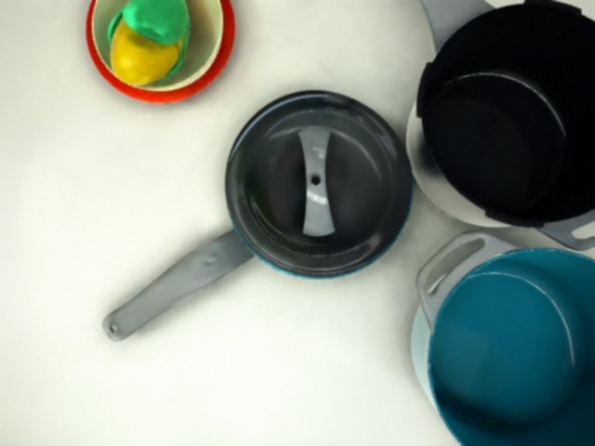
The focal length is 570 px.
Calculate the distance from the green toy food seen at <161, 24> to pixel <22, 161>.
The Euclidean distance from the green toy food seen at <161, 24> to pixel <22, 161> measures 14.0 cm.

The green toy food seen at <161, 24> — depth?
The range from the camera to the green toy food seen at <161, 24> is 32.2 cm.

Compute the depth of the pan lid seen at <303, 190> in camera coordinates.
From where the picture was taken, the pan lid seen at <303, 190> is about 34.4 cm away.

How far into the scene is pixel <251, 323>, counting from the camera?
The z-distance from the camera to pixel <251, 323> is 36.6 cm.

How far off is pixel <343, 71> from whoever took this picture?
The z-distance from the camera to pixel <343, 71> is 37.6 cm.

